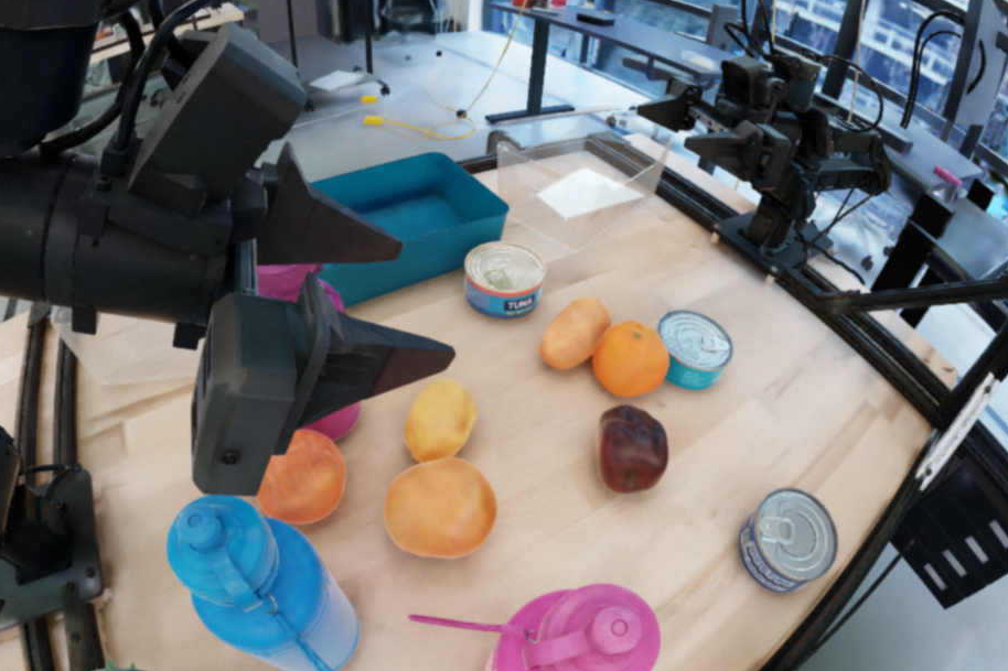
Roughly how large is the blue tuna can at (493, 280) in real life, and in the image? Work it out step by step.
Actual span ~ 8.3 cm
Edges: (464, 280), (543, 280)
Span in the image = 543 - 464 = 79 px
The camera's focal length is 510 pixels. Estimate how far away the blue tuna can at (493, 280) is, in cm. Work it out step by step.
Depth = focal length * actual span / span in the image = 510 * 8.3 / 79 = 53.6 cm
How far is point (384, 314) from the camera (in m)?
0.54
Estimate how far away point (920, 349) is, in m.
0.54
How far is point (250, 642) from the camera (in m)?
0.19
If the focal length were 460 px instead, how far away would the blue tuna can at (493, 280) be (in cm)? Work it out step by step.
Depth = focal length * actual span / span in the image = 460 * 8.3 / 79 = 48.3 cm
